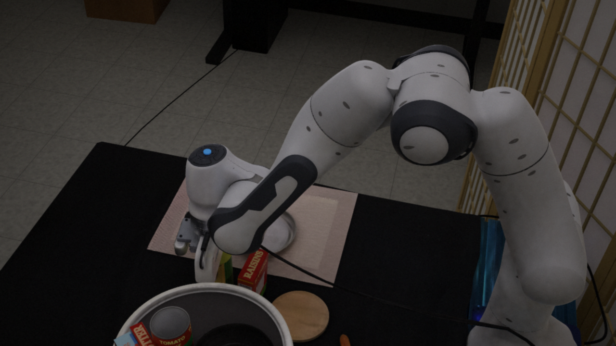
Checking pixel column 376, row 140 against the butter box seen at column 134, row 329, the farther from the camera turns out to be pixel column 376, row 140.
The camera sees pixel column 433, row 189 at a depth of 288 centimetres.
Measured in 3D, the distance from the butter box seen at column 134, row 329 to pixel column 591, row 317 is 113 centimetres.
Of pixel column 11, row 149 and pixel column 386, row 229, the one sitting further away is pixel column 11, row 149.
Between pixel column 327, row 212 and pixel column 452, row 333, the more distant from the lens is pixel column 327, row 212.
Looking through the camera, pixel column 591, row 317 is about 166 centimetres away.
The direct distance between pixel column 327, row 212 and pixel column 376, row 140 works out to 152 centimetres.
